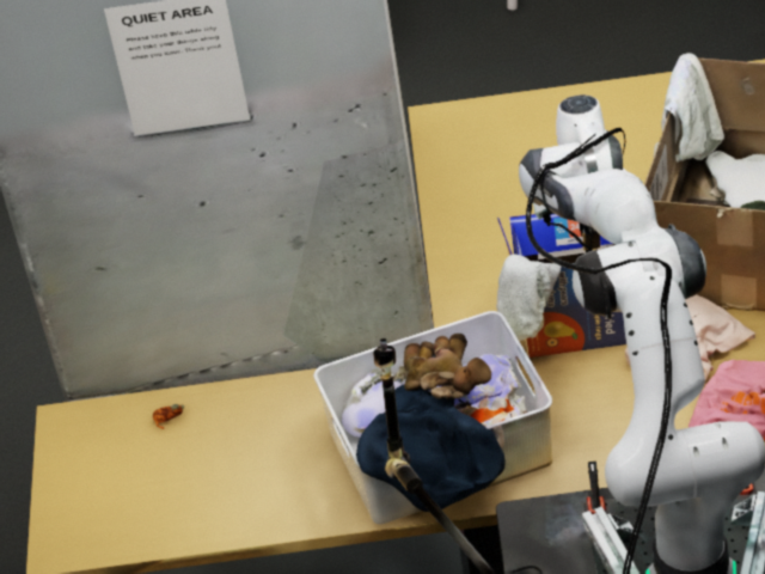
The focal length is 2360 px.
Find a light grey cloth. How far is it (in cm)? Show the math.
Position in the image: (526, 284)
Opposite edges: (498, 290), (546, 304)
Span in pixels = √((546 - 498)² + (304 - 290)²) = 50 px
Actual span ≈ 9.8 cm
Depth = focal length · actual span / span in pixels = 2360 · 9.8 / 50 = 462.6 cm
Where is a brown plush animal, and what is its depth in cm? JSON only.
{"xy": [461, 383], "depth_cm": 428.3}
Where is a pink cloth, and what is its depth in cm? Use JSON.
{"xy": [728, 384], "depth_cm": 451.3}
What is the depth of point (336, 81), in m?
4.229
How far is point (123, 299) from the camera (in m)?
4.520
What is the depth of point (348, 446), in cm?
426.7
